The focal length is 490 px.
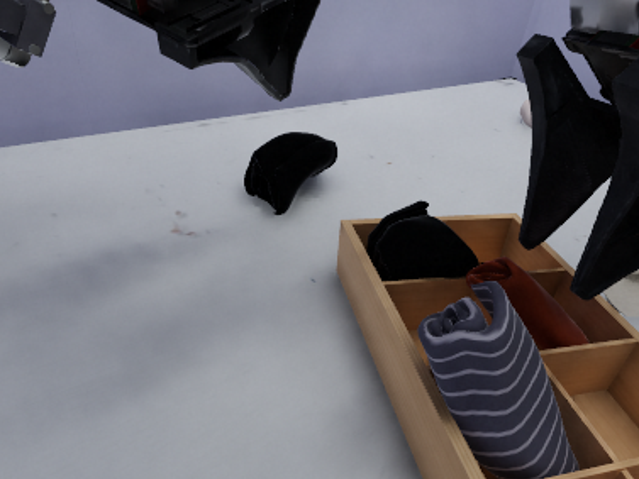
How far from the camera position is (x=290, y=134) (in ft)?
1.608

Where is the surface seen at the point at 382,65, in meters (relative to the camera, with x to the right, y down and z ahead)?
(0.108, -0.277, 0.820)

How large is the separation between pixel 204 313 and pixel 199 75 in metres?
0.401

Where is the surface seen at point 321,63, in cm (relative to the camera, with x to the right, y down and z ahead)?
(0.8, -25.3, 74.9)

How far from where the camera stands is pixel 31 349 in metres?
0.310

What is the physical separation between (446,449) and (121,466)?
0.167m

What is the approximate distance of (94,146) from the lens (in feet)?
1.819

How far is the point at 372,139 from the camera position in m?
0.648

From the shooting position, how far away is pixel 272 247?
42.4cm

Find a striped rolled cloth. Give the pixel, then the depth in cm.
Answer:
(490, 407), 21.1 cm

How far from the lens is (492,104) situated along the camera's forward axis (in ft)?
2.729

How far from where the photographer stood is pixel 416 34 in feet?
2.724

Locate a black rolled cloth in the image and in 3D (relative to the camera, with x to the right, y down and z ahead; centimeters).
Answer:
(265, 175), at (-4.7, -5.6, 46.5)

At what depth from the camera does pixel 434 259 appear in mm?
320
